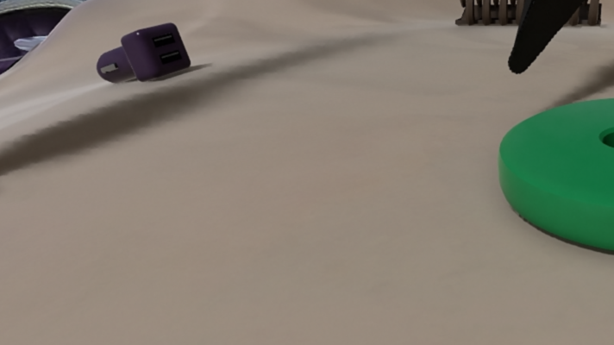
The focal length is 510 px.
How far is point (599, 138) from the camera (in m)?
0.10
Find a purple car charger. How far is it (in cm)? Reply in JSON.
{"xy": [163, 46], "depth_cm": 27.2}
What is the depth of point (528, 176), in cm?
8.7
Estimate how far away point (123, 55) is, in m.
0.28
